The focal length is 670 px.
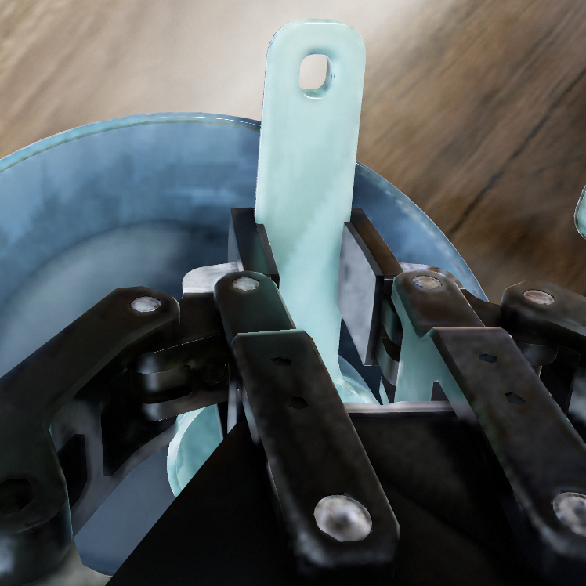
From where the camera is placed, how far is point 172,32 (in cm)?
21.7

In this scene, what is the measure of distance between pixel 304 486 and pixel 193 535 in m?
0.014

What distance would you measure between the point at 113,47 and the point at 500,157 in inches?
5.59

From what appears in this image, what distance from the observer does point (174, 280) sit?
0.224 metres

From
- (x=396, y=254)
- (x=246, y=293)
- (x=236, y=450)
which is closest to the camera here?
(x=236, y=450)

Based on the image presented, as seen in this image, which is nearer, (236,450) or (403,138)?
(236,450)

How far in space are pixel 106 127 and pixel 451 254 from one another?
92 mm

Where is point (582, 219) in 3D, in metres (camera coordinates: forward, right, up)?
(0.204, 0.082, 0.022)

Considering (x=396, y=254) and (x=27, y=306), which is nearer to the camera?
(x=396, y=254)

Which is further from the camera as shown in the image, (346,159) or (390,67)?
(390,67)

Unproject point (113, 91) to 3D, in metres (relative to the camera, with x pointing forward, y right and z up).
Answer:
(0.215, -0.060, 0.067)

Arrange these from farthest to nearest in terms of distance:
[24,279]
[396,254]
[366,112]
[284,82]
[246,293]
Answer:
[366,112] → [24,279] → [396,254] → [284,82] → [246,293]

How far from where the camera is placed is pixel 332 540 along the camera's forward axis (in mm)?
70

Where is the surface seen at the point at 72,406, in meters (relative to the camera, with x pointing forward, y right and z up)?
(0.094, -0.031, -0.016)

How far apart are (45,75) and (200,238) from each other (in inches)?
2.95

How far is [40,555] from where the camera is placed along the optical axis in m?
0.076

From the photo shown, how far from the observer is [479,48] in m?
0.243

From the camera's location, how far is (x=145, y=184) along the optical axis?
0.611ft

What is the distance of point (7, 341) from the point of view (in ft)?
0.700

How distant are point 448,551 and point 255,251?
7.6 cm

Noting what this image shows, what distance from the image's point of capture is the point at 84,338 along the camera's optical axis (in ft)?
0.345

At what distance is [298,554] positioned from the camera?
71 millimetres

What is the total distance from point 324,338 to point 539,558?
96 millimetres
